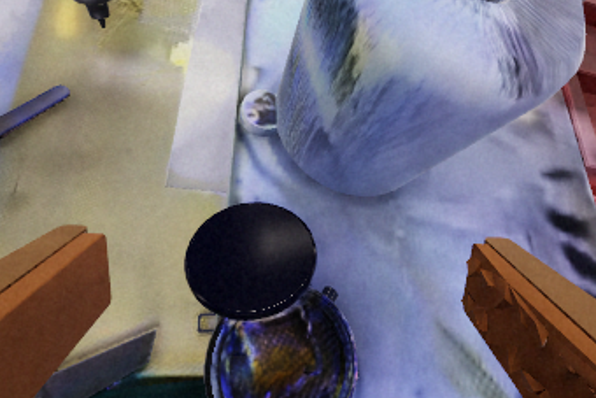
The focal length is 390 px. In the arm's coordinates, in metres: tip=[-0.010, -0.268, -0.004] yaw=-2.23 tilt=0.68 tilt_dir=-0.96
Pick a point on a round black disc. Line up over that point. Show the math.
Round black disc: pixel (230, 260)
Going straight down, the gripper lands at: (241, 300)
Offset right in the image ≈ -0.005 m
Offset up in the image ≈ 0.013 m
Image right, in the arm's axes = (cos(yaw), sin(yaw)) = (cos(-2.23), sin(-2.23)) = (-0.612, -0.790)
Image up, in the arm's axes = (-sin(yaw), cos(yaw)) = (0.790, -0.612)
Move = offset right * image right + offset up * image up = -0.005 * (-0.612, -0.790) + 0.013 * (0.790, -0.612) = (0.013, -0.004) m
Target = tip + move = (-0.010, -0.268) + (0.013, -0.004) = (0.003, -0.272) m
Distance to move = sqrt(0.013^2 + (-0.004)^2) = 0.014 m
Lined up before moving (within 0.02 m)? 0.014 < 0.02, so yes
